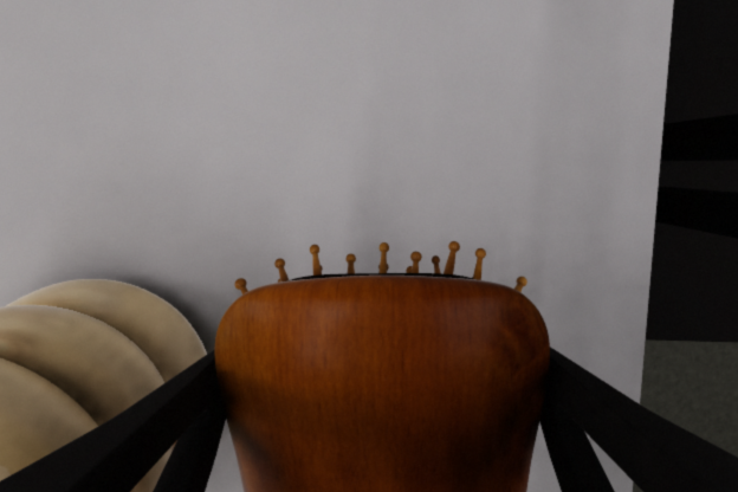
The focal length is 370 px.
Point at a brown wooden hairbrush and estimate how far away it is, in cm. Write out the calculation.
Location: (386, 406)
Edges: (218, 388), (546, 388)
Apparent span = 546 - 218 = 328 px
Real span ≈ 7.9 cm
Distance = focal length · real span / apparent span = 370 · 7.9 / 328 = 8.9 cm
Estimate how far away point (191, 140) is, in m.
0.173
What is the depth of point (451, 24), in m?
0.173
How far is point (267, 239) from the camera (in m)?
0.178
